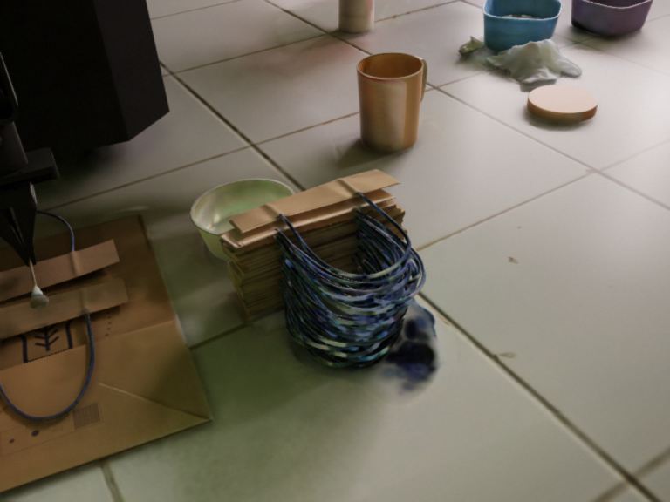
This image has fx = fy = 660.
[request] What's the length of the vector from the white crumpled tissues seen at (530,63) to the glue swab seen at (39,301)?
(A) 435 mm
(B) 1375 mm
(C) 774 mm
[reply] C
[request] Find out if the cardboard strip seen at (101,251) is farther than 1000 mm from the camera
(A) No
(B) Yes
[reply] A
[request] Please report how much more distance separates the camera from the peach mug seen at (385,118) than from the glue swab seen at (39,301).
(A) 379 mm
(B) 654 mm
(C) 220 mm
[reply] C
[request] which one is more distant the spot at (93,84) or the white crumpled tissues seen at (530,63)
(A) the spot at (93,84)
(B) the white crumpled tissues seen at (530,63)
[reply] B
